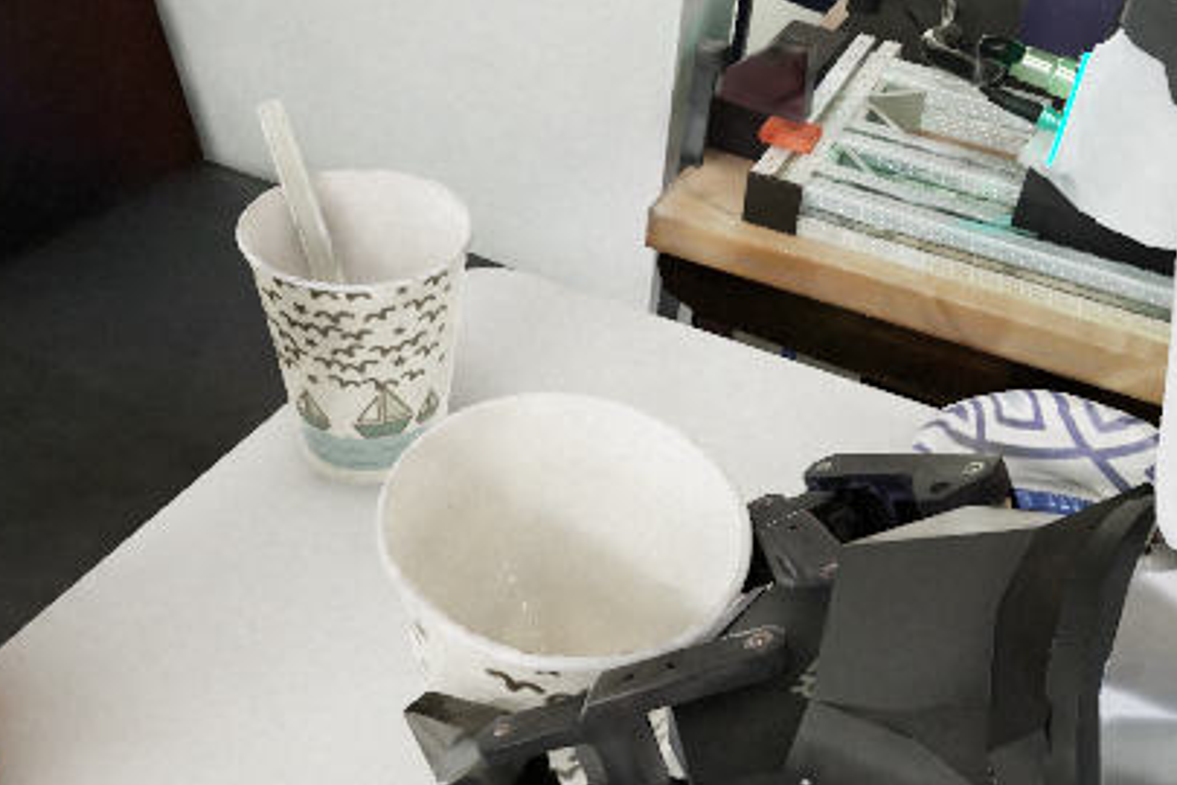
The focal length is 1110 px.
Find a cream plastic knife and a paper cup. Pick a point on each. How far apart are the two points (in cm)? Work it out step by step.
Cream plastic knife: pixel (318, 248), depth ≈ 46.6 cm
Paper cup: pixel (402, 318), depth ≈ 42.5 cm
Gap in the image plane ≈ 5.6 cm
Depth gap = 46.6 - 42.5 = 4.1 cm
Total distance = √(gap in the image plane² + depth gap²) = √(5.6² + 4.1²) = 6.9 cm
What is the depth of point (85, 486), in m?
0.773
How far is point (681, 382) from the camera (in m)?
0.566
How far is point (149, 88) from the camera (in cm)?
106.2
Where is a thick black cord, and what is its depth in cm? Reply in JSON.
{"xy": [1004, 53], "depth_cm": 78.4}
